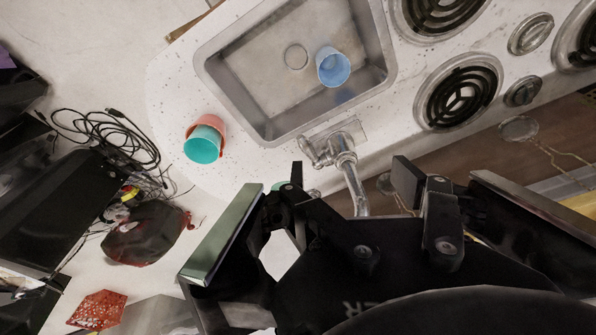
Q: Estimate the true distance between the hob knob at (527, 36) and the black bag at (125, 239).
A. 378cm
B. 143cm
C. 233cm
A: B
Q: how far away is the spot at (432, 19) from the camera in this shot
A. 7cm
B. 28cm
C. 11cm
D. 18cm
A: B
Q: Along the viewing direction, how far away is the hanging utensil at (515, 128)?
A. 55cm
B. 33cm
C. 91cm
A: B
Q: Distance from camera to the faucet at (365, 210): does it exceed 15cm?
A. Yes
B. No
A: A
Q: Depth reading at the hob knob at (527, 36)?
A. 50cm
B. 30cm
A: B
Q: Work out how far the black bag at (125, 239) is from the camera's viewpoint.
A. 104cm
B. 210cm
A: A
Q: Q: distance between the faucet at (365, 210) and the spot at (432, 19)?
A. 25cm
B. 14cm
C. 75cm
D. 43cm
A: A
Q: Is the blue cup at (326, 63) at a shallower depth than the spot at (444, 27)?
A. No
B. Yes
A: A
